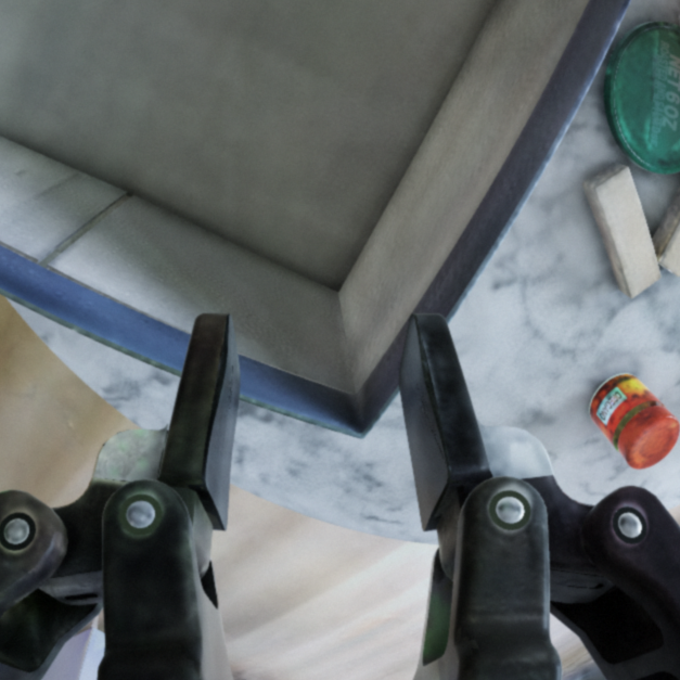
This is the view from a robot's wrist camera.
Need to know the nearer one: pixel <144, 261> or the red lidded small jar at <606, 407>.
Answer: Pixel <144, 261>.
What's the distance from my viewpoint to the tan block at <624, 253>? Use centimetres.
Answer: 25.0 centimetres.
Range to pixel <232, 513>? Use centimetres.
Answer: 138.3 centimetres.
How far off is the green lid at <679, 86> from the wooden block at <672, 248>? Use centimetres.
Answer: 9.5 centimetres.
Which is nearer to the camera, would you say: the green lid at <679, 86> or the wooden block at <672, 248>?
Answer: The green lid.
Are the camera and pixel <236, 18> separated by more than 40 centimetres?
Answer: No.
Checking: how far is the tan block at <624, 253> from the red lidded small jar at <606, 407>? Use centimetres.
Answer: 10.6 centimetres.
